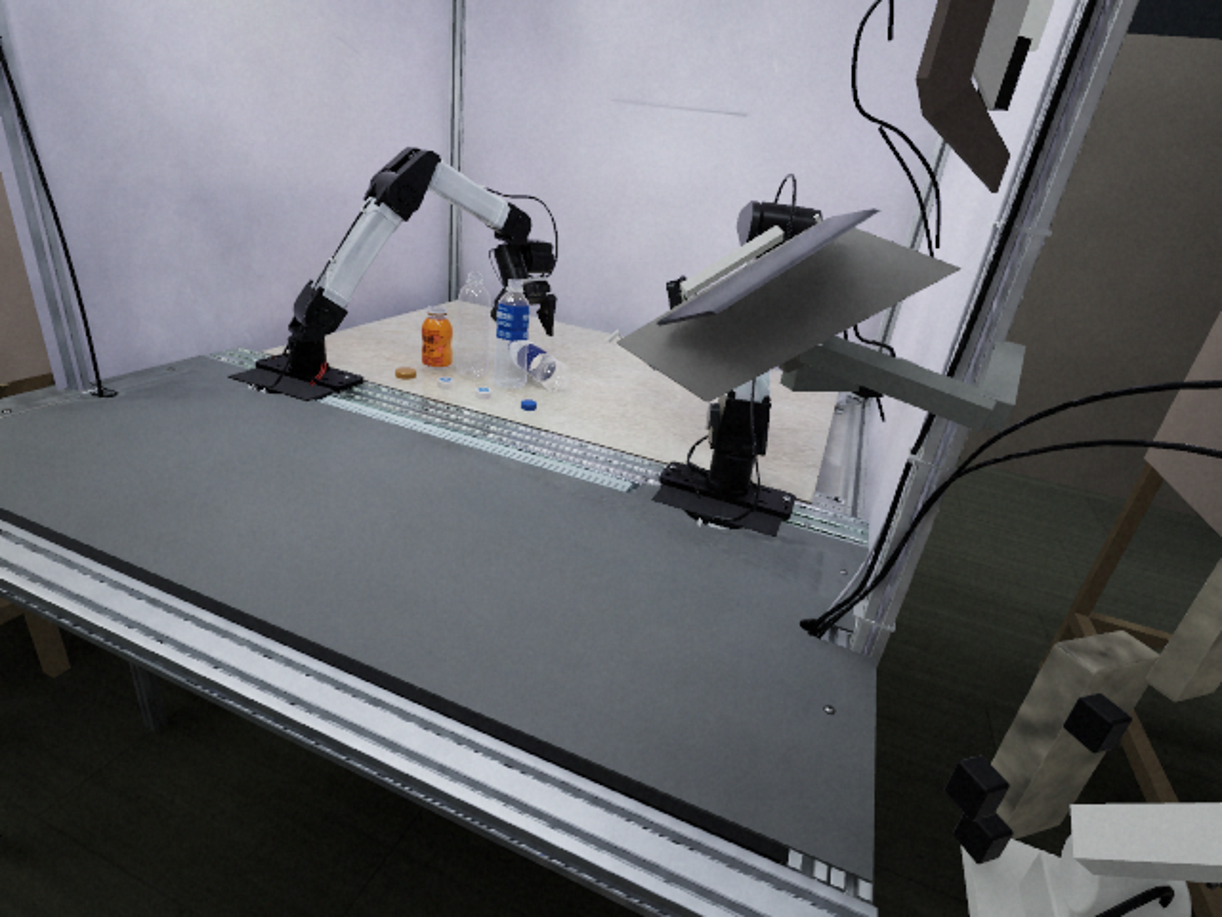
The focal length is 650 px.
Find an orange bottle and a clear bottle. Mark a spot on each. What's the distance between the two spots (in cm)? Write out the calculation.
Orange bottle: at (440, 321), depth ≈ 128.6 cm
Clear bottle: at (547, 367), depth ≈ 126.4 cm
Difference in the image plane ≈ 23.5 cm
Depth difference = 128.6 - 126.4 = 2.2 cm
Distance = sqrt(difference in the image plane^2 + depth difference^2) = sqrt(23.5^2 + 2.2^2) = 23.6 cm
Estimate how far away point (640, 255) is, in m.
1.693
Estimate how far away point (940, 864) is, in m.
1.294
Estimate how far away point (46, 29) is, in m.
0.888
